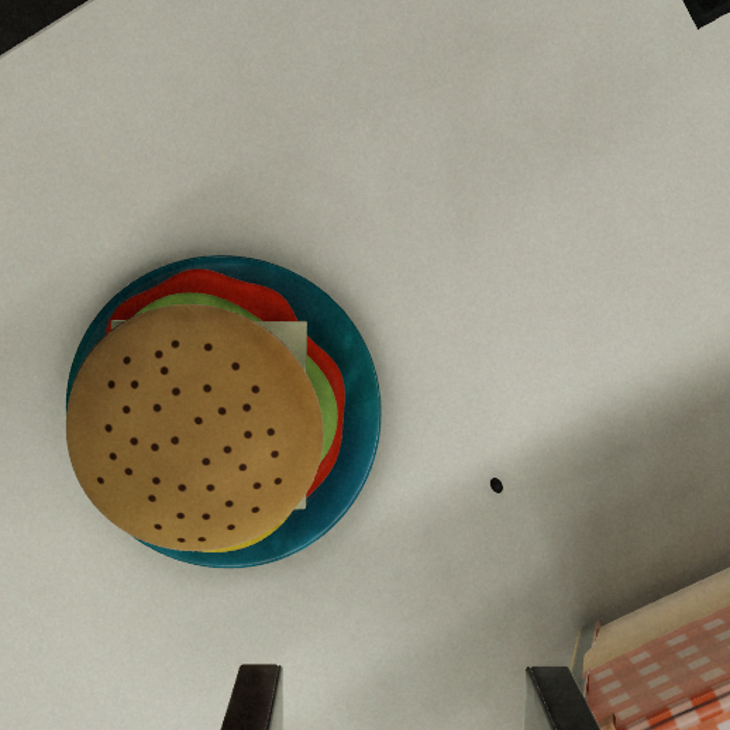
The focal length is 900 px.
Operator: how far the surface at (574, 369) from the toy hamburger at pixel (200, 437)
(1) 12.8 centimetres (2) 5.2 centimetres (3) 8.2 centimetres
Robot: (1)
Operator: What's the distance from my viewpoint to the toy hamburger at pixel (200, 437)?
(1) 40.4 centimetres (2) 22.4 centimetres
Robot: (2)
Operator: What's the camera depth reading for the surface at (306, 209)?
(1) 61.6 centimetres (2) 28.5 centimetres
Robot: (2)
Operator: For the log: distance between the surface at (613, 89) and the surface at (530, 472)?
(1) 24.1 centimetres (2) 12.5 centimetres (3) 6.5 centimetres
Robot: (2)
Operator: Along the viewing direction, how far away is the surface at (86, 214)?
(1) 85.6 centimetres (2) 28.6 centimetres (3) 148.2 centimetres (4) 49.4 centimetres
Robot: (2)
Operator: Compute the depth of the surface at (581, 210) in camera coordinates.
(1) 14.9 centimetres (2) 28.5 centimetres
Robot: (2)
